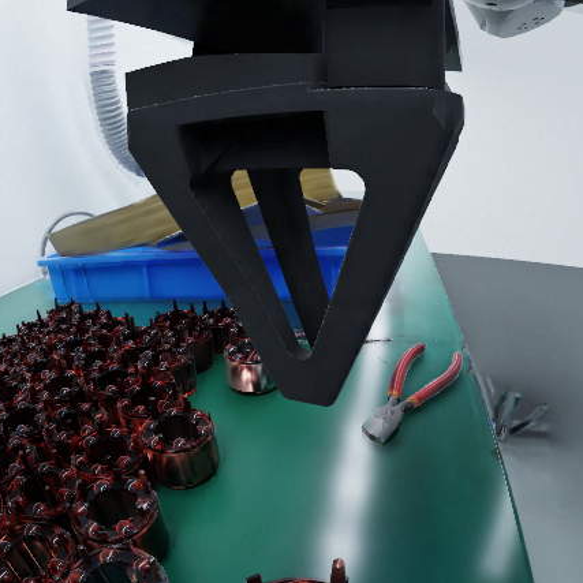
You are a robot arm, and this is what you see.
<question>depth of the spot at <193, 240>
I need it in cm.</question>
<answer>I'd say 9.3 centimeters.</answer>
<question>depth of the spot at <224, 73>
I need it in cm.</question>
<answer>I'd say 6.9 centimeters.</answer>
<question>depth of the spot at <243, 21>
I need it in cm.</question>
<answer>I'd say 8.5 centimeters.</answer>
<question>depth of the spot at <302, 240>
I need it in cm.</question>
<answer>I'd say 13.0 centimeters.</answer>
